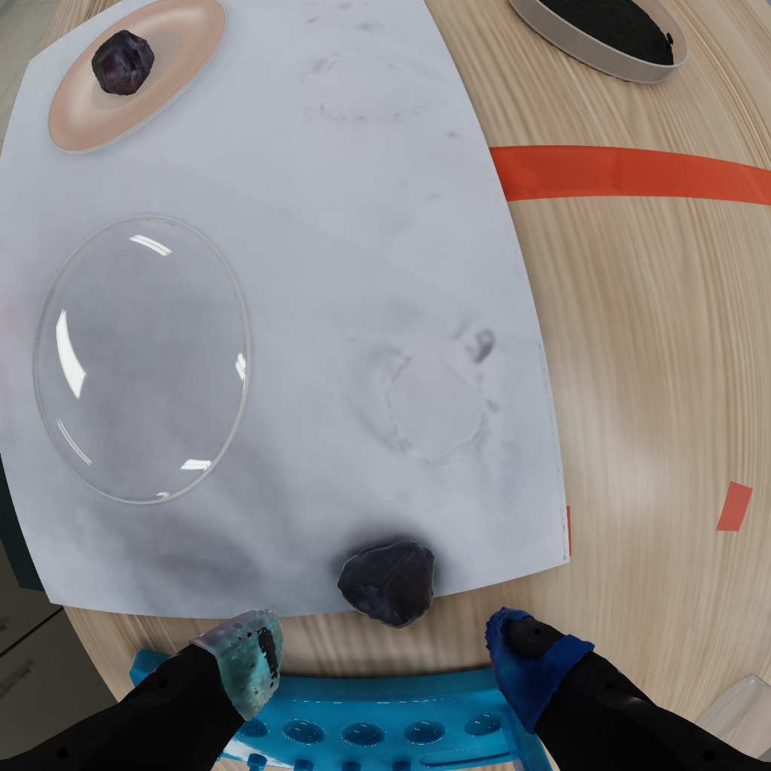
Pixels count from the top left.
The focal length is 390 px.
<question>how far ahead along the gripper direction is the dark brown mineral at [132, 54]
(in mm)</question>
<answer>Approximately 40 millimetres.</answer>
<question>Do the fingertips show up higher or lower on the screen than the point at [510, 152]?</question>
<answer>Lower.</answer>
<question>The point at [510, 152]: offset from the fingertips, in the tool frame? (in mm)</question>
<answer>Right 40 millimetres, up 128 millimetres, forward 45 millimetres.</answer>
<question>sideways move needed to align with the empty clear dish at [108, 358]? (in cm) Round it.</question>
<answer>Left 9 centimetres.</answer>
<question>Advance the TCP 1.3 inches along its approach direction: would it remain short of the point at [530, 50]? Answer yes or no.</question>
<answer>Yes.</answer>
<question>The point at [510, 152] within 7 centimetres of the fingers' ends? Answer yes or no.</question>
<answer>No.</answer>
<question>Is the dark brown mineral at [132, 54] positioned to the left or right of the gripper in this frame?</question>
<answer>Left.</answer>
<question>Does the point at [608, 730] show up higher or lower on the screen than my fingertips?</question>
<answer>Lower.</answer>
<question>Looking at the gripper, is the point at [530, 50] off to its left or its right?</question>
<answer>Right.</answer>
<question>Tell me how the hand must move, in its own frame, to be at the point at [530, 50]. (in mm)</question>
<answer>Right 55 millimetres, up 181 millimetres, forward 56 millimetres.</answer>
